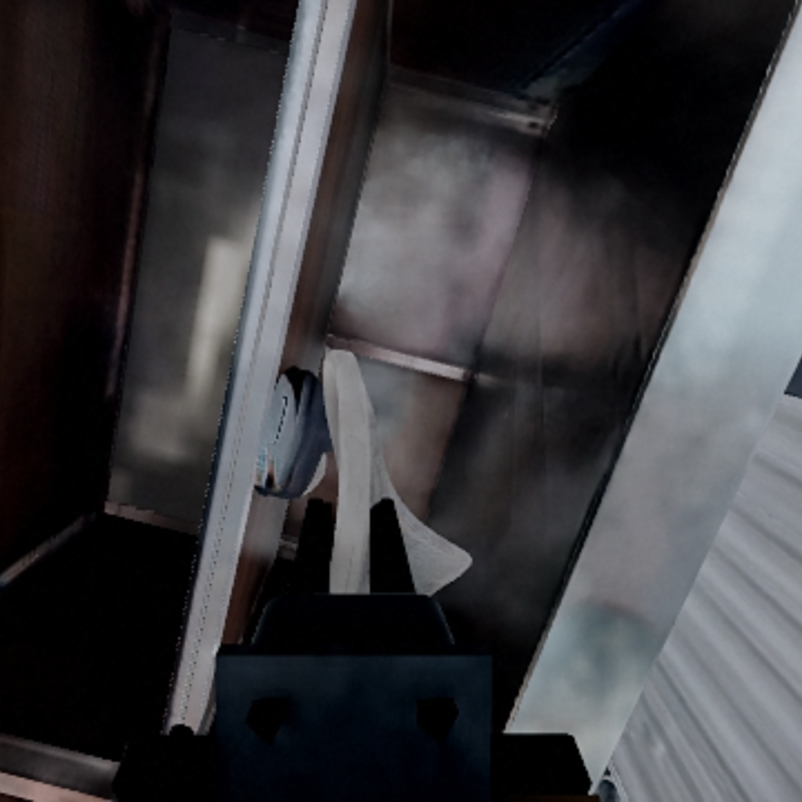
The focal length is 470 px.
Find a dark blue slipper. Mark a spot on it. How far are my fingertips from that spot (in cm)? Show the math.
Where the fingertips would meet: at (350, 531), depth ≈ 14.6 cm
Dark blue slipper: at (286, 466), depth ≈ 34.7 cm
Forward = object depth − fingertip depth = 34.7 − 14.6 = 20.1 cm
Right of the fingertips ≈ -4.7 cm
Down from the fingertips ≈ 0.8 cm
Straight-line distance = √(forward² + right² + down²) = √(20.1² + (-4.7)² + 0.8²) = 20.7 cm
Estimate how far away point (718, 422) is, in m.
0.294
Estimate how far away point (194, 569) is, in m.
0.365
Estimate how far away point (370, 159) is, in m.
0.673
